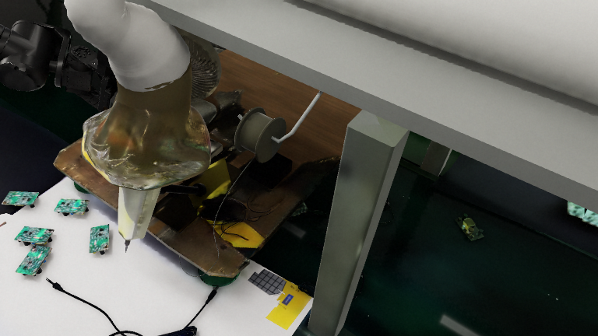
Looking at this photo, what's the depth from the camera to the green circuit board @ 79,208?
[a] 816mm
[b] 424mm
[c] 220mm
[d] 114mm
a

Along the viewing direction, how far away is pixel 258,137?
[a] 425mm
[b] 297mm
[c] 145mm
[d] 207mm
a

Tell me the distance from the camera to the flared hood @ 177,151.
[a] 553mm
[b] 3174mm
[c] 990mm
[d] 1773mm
a

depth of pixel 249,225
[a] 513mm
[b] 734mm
b

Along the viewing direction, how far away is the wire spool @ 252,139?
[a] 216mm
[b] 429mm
b

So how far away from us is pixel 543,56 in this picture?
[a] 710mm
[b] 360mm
b

